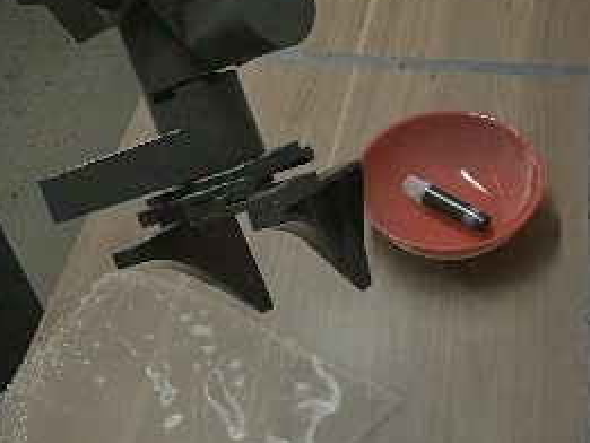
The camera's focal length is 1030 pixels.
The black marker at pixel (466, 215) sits 88.8 cm from the camera.
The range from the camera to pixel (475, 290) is 86.8 cm.
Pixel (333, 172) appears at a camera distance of 60.0 cm.
